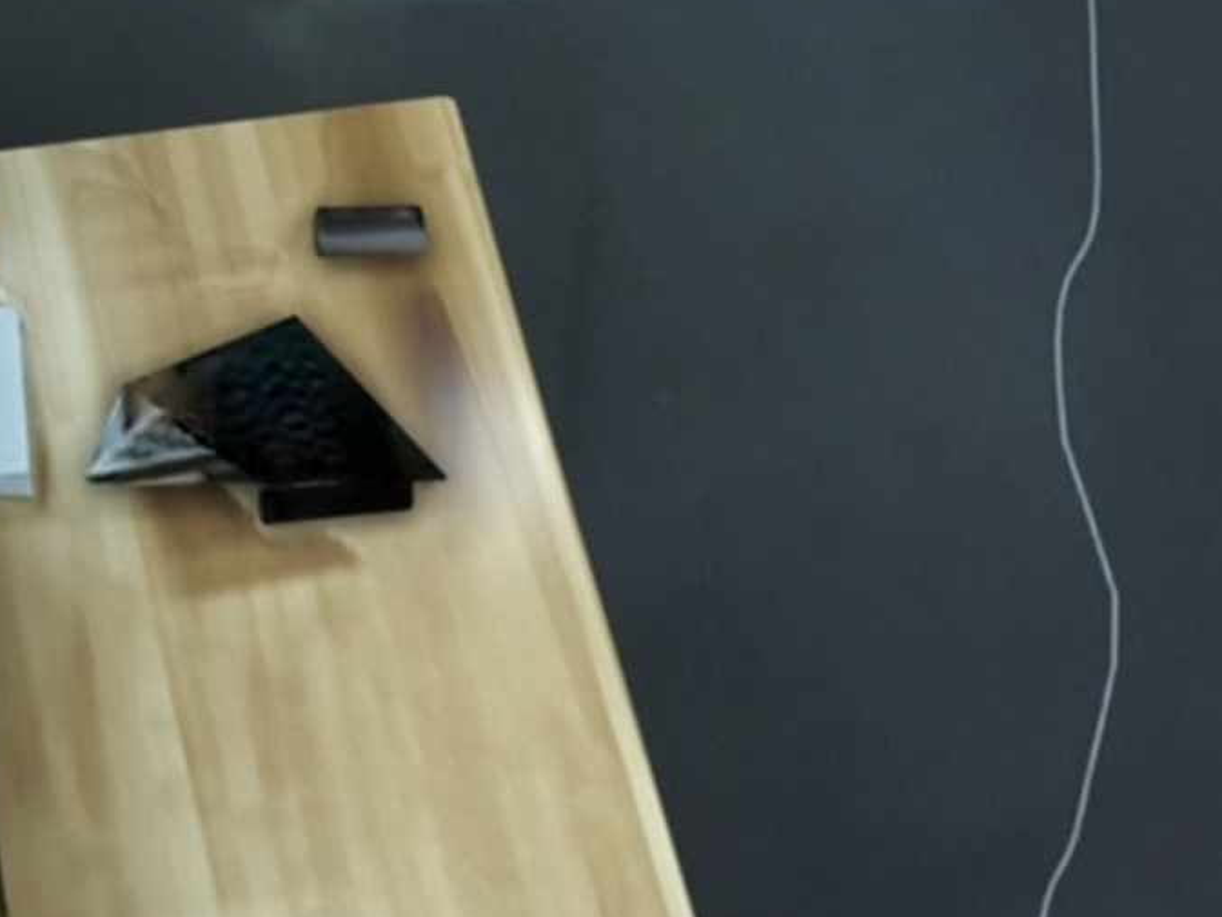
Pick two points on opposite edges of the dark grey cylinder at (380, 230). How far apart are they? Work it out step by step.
True span ≈ 9.5 cm
Endpoints: (314, 232), (424, 229)
Span in pixels = sqrt((424 - 314)^2 + (232 - 229)^2) = 110 px
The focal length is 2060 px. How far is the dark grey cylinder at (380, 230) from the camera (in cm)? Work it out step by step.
Distance from the camera = focal length * true span / span in pixels = 2060 * 9.5 / 110 = 177.9 cm
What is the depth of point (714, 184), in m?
3.018
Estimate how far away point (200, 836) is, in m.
1.586
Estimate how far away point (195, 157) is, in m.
1.828
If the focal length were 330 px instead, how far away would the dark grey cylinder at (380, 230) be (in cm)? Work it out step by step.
Distance from the camera = focal length * true span / span in pixels = 330 * 9.5 / 110 = 28.5 cm
